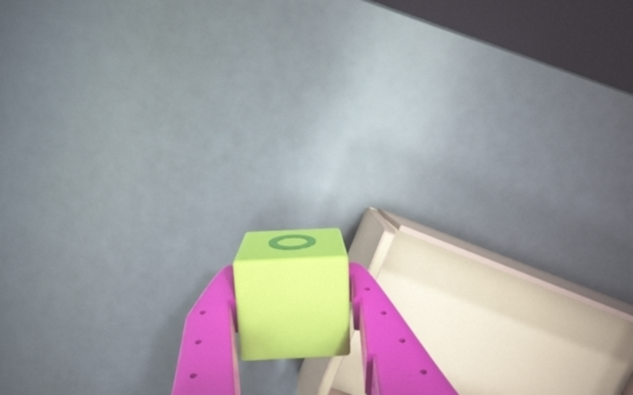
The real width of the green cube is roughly 0.031 m.
